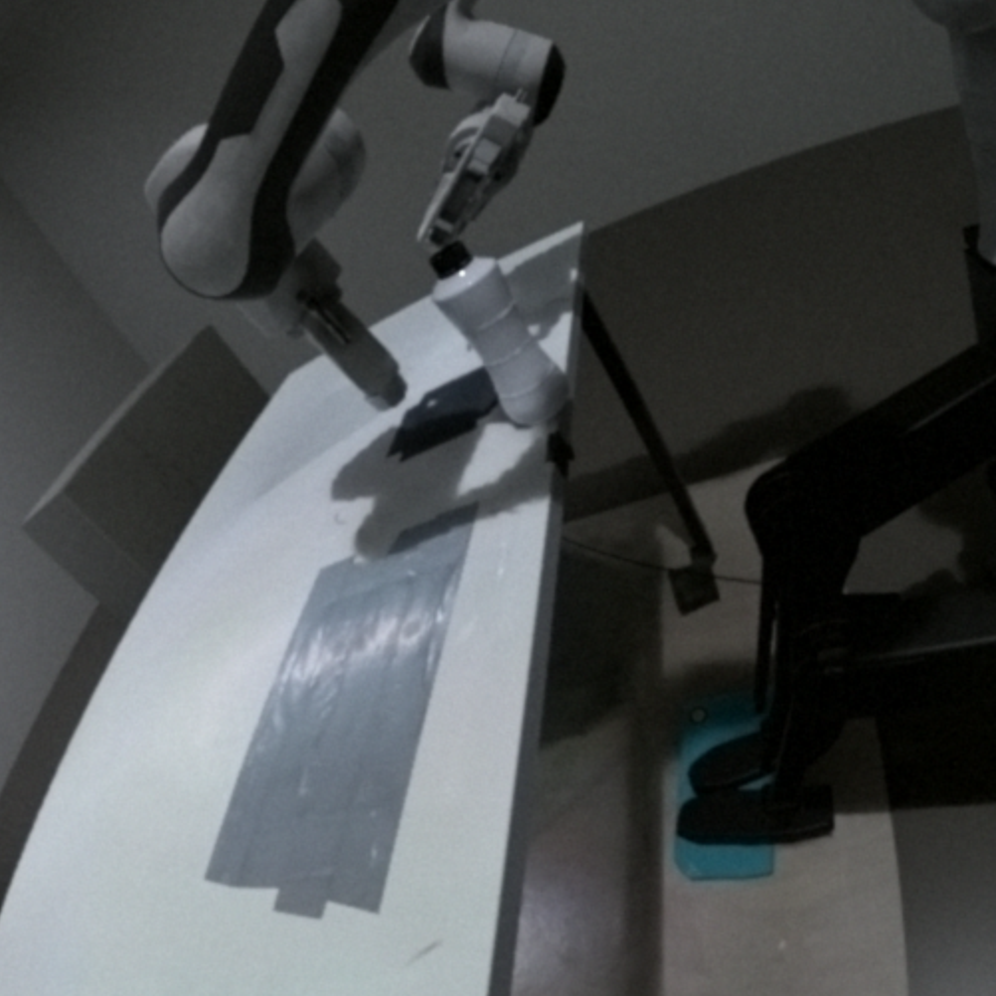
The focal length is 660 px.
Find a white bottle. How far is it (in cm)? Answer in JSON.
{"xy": [474, 301], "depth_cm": 52.3}
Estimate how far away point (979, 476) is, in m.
1.179
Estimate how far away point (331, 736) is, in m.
0.446
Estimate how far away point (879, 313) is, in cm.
172.3
